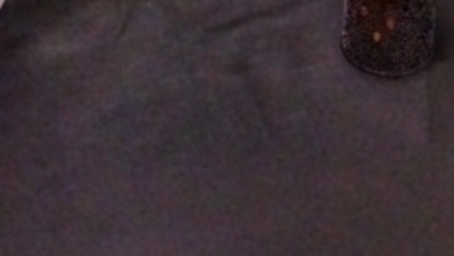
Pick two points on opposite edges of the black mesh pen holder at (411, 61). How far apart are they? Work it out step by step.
True size ≈ 7.9 cm
Edge pixels: (344, 4), (435, 8)
Apparent size = √((435 − 344)² + (8 − 4)²) = 91 px
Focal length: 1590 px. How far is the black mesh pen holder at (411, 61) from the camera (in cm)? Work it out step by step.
Depth = focal length × true size / apparent size = 1590 × 7.9 / 91 = 138.0 cm
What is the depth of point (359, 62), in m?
1.451
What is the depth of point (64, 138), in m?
1.419
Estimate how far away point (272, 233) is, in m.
1.315
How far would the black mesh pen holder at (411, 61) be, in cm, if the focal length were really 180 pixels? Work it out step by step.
Depth = focal length × true size / apparent size = 180 × 7.9 / 91 = 15.6 cm
